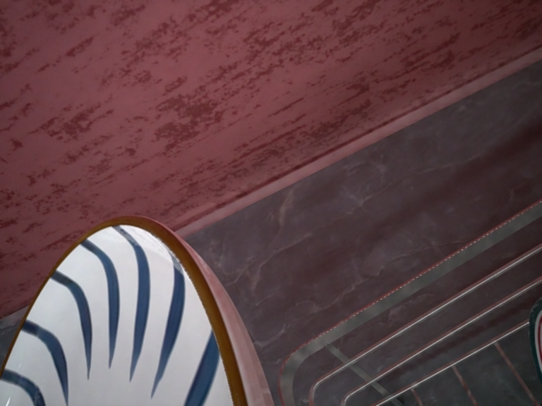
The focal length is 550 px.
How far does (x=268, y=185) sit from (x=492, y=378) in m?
0.294

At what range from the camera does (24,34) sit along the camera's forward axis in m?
0.402

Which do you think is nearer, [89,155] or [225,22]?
[225,22]

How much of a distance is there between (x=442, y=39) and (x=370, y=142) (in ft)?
0.377

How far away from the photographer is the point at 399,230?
45.2 centimetres

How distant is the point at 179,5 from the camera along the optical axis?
15.80 inches

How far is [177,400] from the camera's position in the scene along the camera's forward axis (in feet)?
0.430

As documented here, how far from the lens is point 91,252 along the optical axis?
18.4 centimetres

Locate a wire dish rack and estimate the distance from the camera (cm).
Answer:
(351, 322), 31.3 cm

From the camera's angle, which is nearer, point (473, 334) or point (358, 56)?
point (473, 334)

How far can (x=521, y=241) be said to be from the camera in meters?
0.396

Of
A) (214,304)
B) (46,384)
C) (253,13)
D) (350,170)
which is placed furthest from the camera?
(350,170)

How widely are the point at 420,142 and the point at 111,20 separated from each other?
0.897 feet

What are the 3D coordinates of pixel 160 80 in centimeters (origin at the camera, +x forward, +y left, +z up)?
(45.3, 9.1, 10.1)

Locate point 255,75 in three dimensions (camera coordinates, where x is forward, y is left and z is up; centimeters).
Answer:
(46.4, 1.3, 10.8)

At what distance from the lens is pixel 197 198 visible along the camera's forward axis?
23.25 inches

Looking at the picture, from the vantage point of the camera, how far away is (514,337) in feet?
1.206

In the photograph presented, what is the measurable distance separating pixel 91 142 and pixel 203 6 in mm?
172
